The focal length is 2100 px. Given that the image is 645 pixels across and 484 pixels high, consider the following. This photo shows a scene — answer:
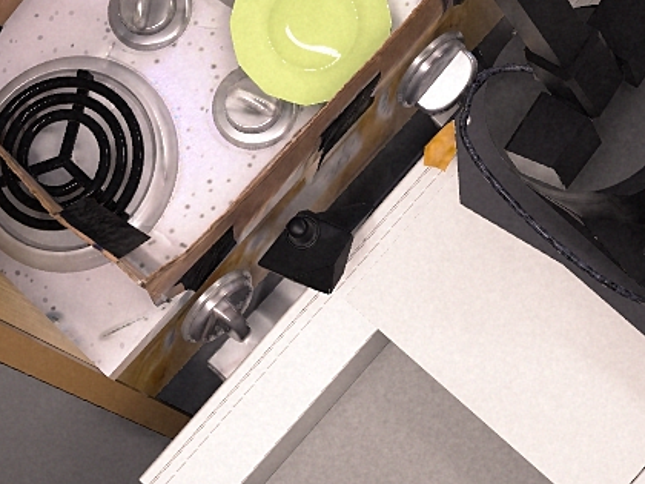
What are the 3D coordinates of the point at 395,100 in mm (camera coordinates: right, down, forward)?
(44, -84, 1253)

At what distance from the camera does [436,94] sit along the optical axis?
1247mm

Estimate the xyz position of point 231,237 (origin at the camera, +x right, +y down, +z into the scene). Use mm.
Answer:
(-52, -3, 1187)

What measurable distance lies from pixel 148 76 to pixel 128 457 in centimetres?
25.2

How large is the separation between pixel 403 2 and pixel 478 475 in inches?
10.81

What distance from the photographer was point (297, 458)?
117.8 cm

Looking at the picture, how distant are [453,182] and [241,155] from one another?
130mm

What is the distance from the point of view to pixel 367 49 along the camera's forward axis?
119.2 cm

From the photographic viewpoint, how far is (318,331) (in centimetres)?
115.8

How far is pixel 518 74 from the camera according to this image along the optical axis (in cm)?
105.9

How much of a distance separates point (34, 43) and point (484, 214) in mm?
301

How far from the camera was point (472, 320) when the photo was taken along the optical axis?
114.0 cm

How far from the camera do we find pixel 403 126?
4.247 ft

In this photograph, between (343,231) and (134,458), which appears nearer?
(343,231)

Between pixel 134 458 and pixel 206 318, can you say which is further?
pixel 134 458

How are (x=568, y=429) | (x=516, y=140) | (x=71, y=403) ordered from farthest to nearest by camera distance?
(x=71, y=403)
(x=568, y=429)
(x=516, y=140)

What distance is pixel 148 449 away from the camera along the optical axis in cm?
134.3
